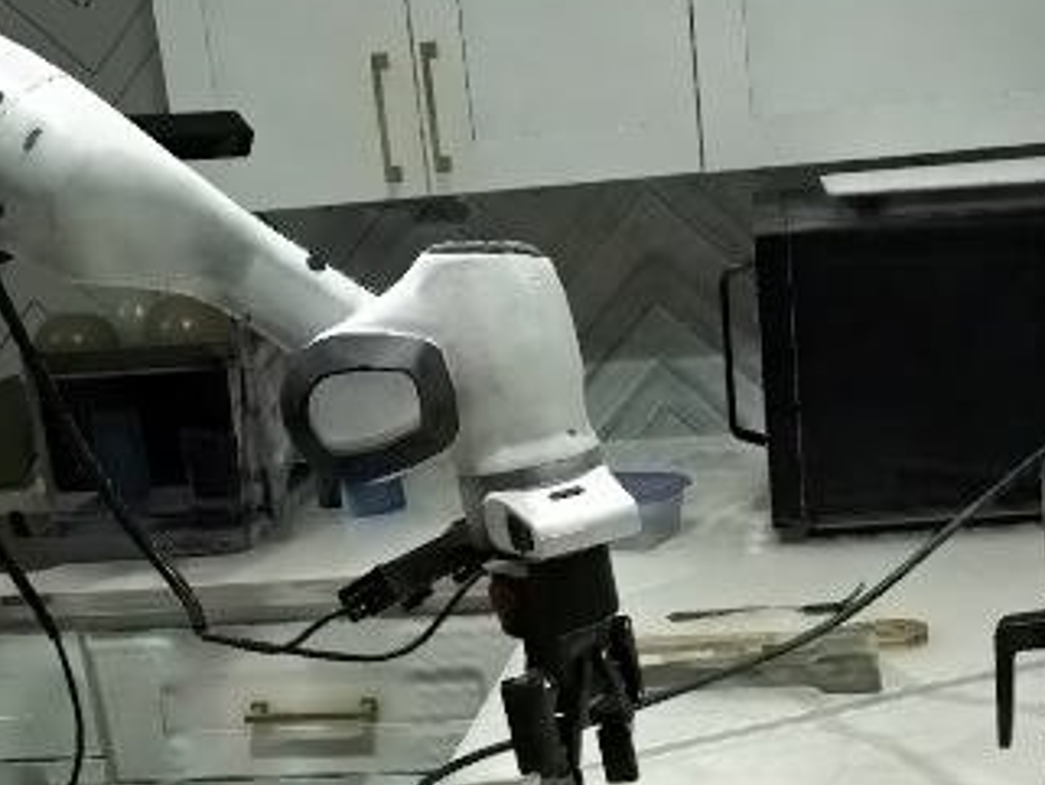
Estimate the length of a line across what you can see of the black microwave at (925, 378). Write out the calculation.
True size ≈ 32.6 cm
Opposite edges: (921, 211), (929, 530)
Size in pixels = √((929 - 921)² + (530 - 211)²) = 319 px
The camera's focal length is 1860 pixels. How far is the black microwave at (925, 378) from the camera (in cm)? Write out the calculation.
Distance from the camera = focal length · true size / size in pixels = 1860 · 32.6 / 319 = 190.1 cm
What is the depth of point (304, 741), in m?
2.120
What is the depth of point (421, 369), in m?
1.064
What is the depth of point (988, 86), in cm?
208.1
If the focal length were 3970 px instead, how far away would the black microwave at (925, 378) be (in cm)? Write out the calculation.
Distance from the camera = focal length · true size / size in pixels = 3970 · 32.6 / 319 = 405.7 cm
